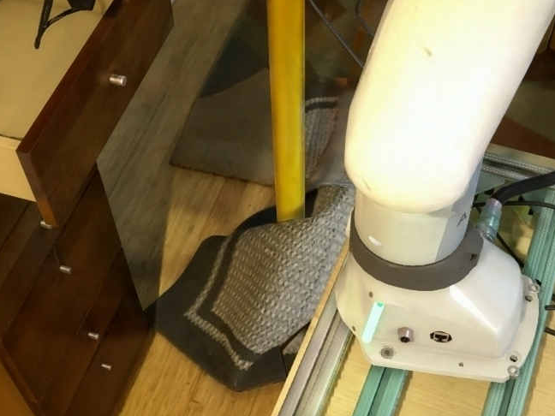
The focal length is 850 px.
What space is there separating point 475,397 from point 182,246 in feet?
4.142

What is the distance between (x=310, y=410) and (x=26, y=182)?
1.290 feet

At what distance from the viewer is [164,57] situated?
8.287 ft

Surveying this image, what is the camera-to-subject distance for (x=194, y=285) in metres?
2.002

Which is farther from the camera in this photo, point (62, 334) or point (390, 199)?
point (62, 334)

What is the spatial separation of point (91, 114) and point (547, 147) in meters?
1.590

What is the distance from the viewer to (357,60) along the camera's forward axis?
102.8 cm

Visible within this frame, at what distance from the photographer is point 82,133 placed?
94.8cm

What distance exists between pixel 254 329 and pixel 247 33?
106.6 centimetres

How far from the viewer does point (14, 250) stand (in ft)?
4.091

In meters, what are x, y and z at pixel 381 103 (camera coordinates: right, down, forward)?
(0.075, -0.075, 0.618)

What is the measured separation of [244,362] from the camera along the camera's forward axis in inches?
71.87

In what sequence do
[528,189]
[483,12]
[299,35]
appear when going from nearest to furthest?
[483,12] → [528,189] → [299,35]

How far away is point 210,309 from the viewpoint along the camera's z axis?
6.393ft

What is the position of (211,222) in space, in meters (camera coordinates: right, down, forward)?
(-0.166, 0.036, 2.151)

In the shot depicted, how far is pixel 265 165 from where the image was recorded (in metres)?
2.246

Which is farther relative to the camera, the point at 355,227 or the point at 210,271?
the point at 210,271
